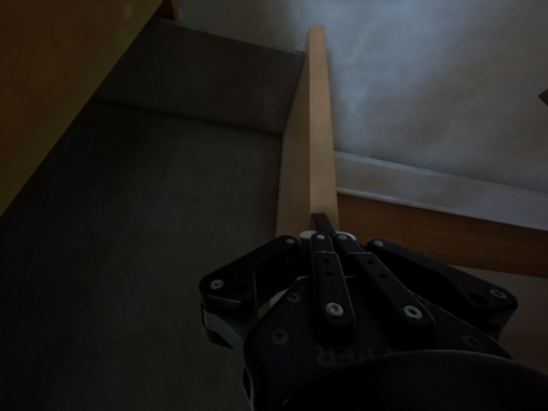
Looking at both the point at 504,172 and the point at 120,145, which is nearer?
the point at 120,145

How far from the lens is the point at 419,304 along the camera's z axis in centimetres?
7.2

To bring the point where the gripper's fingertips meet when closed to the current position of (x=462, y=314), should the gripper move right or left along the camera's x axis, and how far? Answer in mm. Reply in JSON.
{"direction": "right", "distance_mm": 38}

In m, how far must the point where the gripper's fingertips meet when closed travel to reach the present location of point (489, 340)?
0.112

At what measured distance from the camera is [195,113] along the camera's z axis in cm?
44.5

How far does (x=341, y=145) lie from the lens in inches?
25.20

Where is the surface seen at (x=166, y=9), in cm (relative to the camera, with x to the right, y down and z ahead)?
(-16.0, -29.2, 32.2)

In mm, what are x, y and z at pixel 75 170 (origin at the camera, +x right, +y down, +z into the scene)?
(-330, -59, 359)

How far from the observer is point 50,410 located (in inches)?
9.08

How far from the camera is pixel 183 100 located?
0.422 meters

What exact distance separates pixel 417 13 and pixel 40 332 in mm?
715

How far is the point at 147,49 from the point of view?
1.130 feet

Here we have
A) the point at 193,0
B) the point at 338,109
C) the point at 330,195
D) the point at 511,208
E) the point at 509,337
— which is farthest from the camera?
the point at 511,208

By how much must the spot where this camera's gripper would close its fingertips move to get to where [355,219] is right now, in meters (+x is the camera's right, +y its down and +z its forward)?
(0.255, 0.034, 0.593)

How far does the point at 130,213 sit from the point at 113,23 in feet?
0.807

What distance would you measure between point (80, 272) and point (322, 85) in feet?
1.317

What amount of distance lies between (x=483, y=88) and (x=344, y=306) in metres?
0.643

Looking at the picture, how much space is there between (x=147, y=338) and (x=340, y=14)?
58.1 centimetres

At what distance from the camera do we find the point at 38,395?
0.234 meters

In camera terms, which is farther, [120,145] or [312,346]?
[120,145]

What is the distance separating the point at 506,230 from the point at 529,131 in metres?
0.517

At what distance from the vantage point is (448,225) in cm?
82.5

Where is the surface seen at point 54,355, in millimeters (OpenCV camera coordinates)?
(-255, 175, 251)

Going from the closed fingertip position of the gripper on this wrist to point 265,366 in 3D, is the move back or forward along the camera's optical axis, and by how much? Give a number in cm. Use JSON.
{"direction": "back", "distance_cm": 11.2}

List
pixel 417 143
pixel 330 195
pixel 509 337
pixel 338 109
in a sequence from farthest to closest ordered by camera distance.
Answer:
pixel 509 337
pixel 417 143
pixel 338 109
pixel 330 195

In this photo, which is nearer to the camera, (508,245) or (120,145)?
(120,145)

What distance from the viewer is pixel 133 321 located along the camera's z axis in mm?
279
